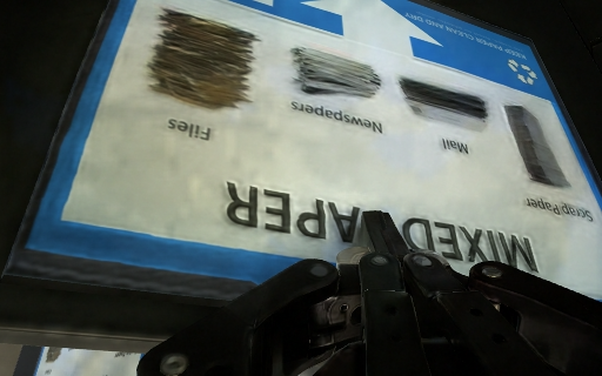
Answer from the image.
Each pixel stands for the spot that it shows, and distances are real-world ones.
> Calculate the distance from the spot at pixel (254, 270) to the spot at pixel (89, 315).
About 53 mm.
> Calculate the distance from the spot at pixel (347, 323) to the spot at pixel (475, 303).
About 38 mm.
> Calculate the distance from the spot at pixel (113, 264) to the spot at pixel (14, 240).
About 30 mm.
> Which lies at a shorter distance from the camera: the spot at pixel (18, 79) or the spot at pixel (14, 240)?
It's the spot at pixel (14, 240).
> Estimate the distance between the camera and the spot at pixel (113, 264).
It's about 137 mm away.
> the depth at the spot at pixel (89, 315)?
Looks like 129 mm.
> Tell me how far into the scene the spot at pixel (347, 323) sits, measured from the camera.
The spot at pixel (347, 323) sits about 124 mm away.
